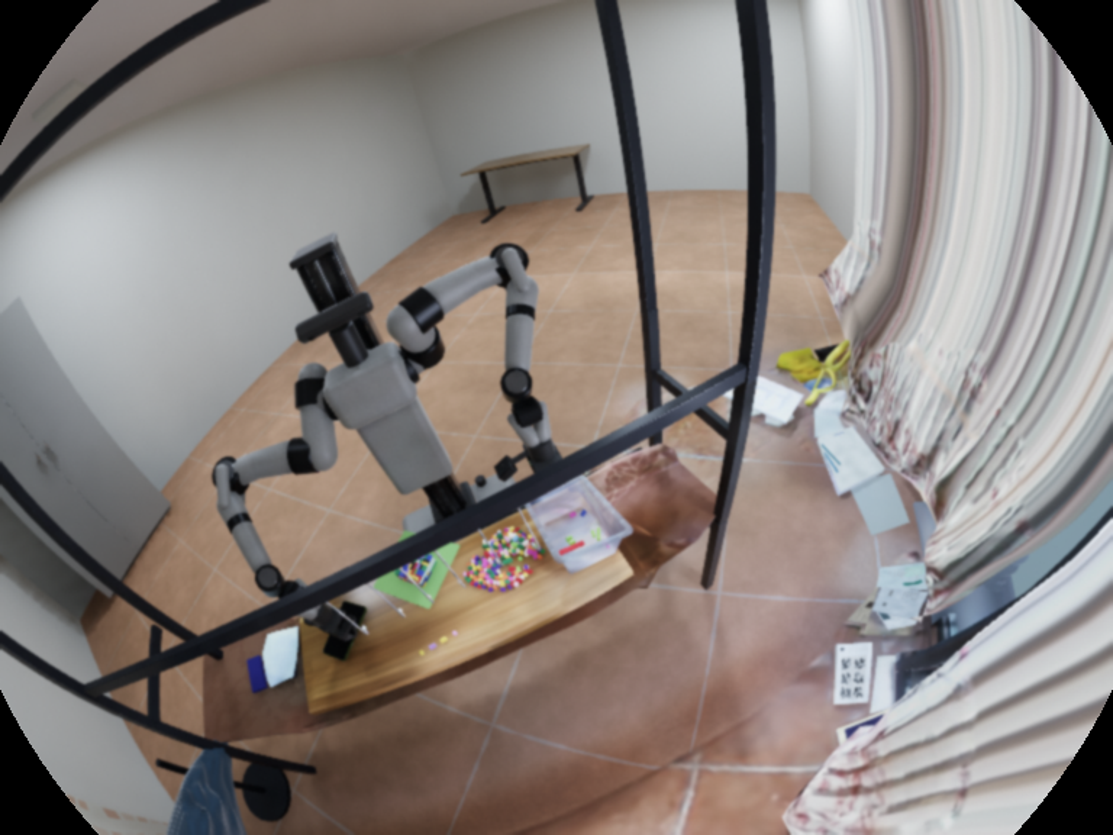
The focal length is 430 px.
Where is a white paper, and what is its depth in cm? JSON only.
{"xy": [283, 667], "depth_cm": 86.4}
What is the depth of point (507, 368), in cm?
86.3
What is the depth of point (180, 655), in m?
0.444
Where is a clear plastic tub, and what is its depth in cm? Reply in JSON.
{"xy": [597, 508], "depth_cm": 99.8}
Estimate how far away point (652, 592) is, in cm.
132.7
